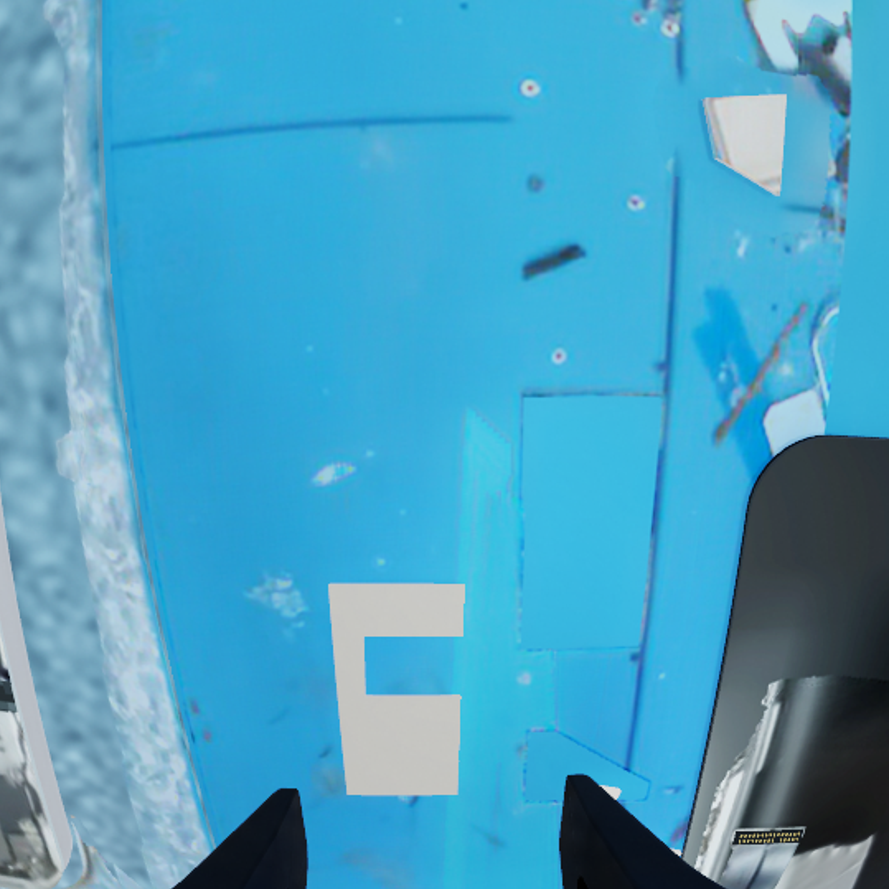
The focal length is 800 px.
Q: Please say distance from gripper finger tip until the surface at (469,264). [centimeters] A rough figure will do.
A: roughly 8 cm
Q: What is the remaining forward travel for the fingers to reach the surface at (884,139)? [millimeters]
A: roughly 16 mm
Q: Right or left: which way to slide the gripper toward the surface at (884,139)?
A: right
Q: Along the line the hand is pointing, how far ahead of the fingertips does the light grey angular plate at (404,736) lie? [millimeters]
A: roughly 14 mm
